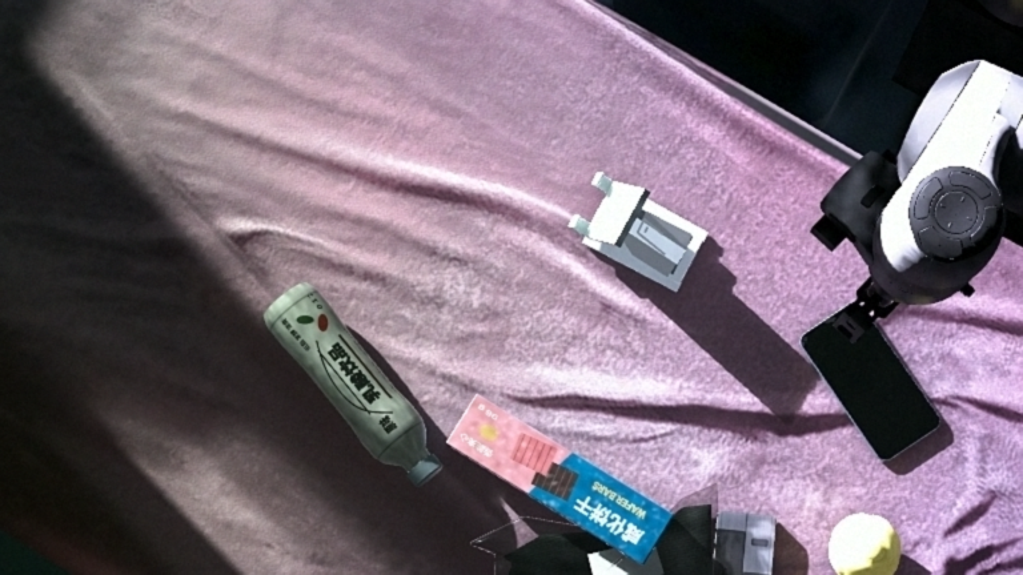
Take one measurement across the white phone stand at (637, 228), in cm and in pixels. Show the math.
Real size ≈ 10.5 cm
Edges: (598, 208), (693, 258)
Apparent size = √((693 − 598)² + (258 − 208)²) = 107 px
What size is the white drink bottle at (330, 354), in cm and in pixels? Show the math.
Real size ≈ 20.9 cm
Edges: (281, 295), (418, 462)
Apparent size = √((418 − 281)² + (462 − 295)²) = 216 px
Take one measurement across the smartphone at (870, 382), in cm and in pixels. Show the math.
Real size ≈ 14.7 cm
Edges: (826, 318), (913, 444)
Apparent size = √((913 − 826)² + (444 − 318)²) = 153 px
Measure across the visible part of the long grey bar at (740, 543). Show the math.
Real size ≈ 5.1 cm
Edges: (720, 542), (773, 546)
Apparent size = √((773 − 720)² + (546 − 542)²) = 53 px
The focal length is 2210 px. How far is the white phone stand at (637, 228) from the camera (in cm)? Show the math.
Distance = focal length × real size ÷ apparent size = 2210 × 10.5 ÷ 107 = 216.9 cm
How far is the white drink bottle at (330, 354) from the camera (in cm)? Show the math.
Distance = focal length × real size ÷ apparent size = 2210 × 20.9 ÷ 216 = 213.8 cm
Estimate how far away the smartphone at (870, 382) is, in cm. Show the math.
Distance = focal length × real size ÷ apparent size = 2210 × 14.7 ÷ 153 = 212.3 cm
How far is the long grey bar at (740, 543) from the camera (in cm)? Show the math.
Distance = focal length × real size ÷ apparent size = 2210 × 5.1 ÷ 53 = 212.7 cm
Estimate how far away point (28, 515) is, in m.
2.17
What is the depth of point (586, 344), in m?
2.17
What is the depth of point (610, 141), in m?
2.19
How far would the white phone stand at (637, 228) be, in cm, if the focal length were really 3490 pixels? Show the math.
Distance = focal length × real size ÷ apparent size = 3490 × 10.5 ÷ 107 = 342.5 cm
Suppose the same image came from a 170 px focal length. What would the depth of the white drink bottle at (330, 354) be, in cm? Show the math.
Distance = focal length × real size ÷ apparent size = 170 × 20.9 ÷ 216 = 16.4 cm
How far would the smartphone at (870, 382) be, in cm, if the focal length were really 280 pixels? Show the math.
Distance = focal length × real size ÷ apparent size = 280 × 14.7 ÷ 153 = 26.9 cm
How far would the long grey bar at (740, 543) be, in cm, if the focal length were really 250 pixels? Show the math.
Distance = focal length × real size ÷ apparent size = 250 × 5.1 ÷ 53 = 24.1 cm
